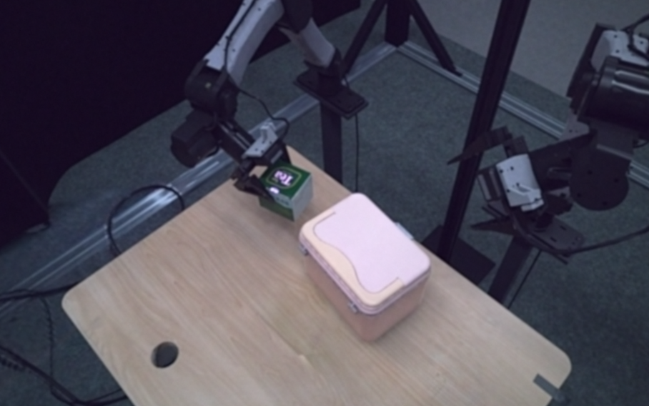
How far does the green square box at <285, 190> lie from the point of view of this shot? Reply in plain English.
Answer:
Along the camera's viewing axis, the green square box at <285, 190> is 0.96m out.
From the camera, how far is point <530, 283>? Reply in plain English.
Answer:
Point <530, 283> sits 1.67m from the camera.
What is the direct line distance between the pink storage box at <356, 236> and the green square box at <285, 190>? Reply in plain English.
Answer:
Measured point to point, the pink storage box at <356, 236> and the green square box at <285, 190> are 0.16m apart.
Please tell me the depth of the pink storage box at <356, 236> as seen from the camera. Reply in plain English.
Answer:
Looking through the camera, the pink storage box at <356, 236> is about 0.91m away.
